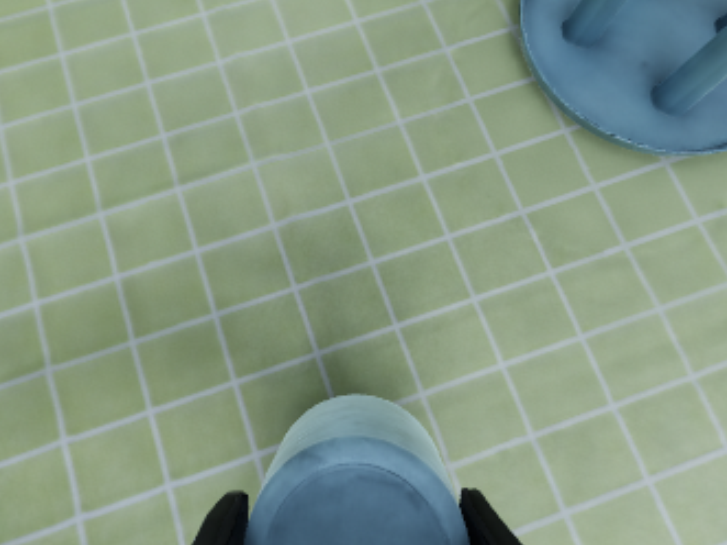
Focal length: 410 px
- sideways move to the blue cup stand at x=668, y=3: Right 21 centimetres.
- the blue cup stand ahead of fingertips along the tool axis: 22 centimetres.
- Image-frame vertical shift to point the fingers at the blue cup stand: Up.
